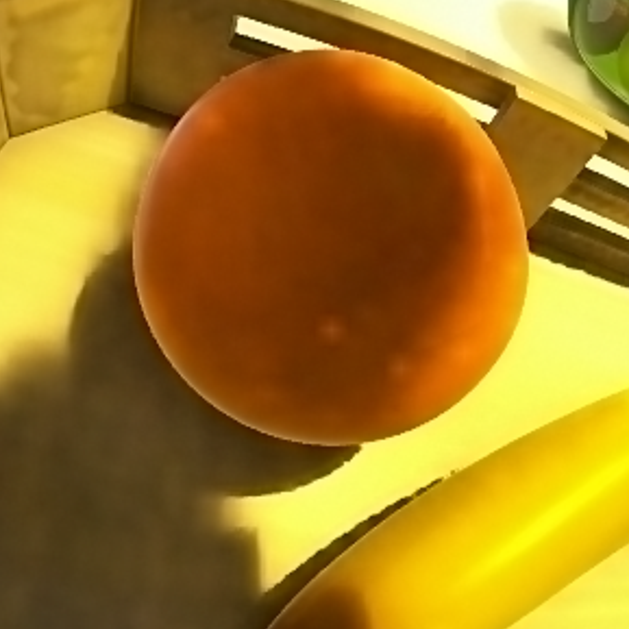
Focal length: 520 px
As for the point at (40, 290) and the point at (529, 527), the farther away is the point at (40, 290).
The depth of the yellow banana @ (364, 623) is three inches.
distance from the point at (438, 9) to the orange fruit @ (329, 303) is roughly ten inches
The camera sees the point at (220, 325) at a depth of three inches.
